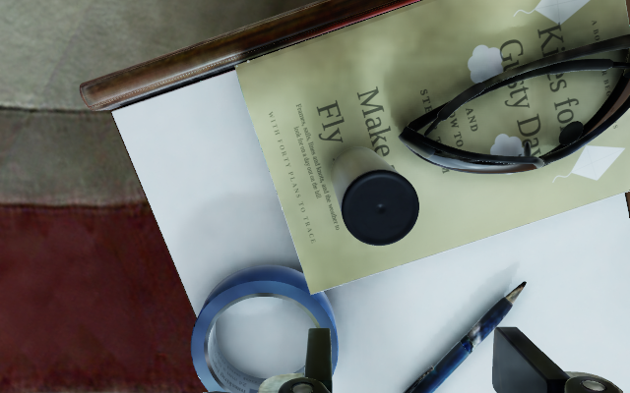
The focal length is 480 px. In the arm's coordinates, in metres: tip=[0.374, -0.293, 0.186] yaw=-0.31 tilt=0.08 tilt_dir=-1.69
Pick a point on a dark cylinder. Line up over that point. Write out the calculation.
Dark cylinder: pixel (365, 185)
Going straight down, the gripper lands at: (366, 243)
Gap right in the image ≈ -0.012 m
Gap up in the image ≈ 0.050 m
Image right, in the arm's axes = (cos(yaw), sin(yaw)) = (cos(-0.31), sin(-0.31)) = (0.952, -0.305)
Image up, in the arm's axes = (-sin(yaw), cos(yaw)) = (0.305, 0.952)
Move = gap right × image right + gap up × image up = -0.012 × (0.952, -0.305) + 0.050 × (0.305, 0.952) = (0.004, 0.051) m
Goal = tip + move = (0.374, -0.293) + (0.004, 0.051) = (0.378, -0.242) m
Length of the move = √(0.004² + 0.051²) = 0.051 m
Lined up before the move (within 0.02 m)? 0.051 ≥ 0.02, so no
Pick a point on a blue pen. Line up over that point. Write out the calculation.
Blue pen: pixel (498, 312)
Going straight down, the gripper lands at: (366, 243)
Gap right in the image ≈ 0.090 m
Gap up in the image ≈ -0.056 m
Image right, in the arm's axes = (cos(yaw), sin(yaw)) = (cos(-0.31), sin(-0.31)) = (0.952, -0.305)
Image up, in the arm's axes = (-sin(yaw), cos(yaw)) = (0.305, 0.952)
Move = gap right × image right + gap up × image up = 0.090 × (0.952, -0.305) + (-0.056) × (0.305, 0.952) = (0.069, -0.081) m
Goal = tip + move = (0.374, -0.293) + (0.069, -0.081) = (0.443, -0.374) m
Length of the move = √(0.069² + (-0.081)²) = 0.106 m
Lined up before the move (within 0.02 m)? 0.106 ≥ 0.02, so no
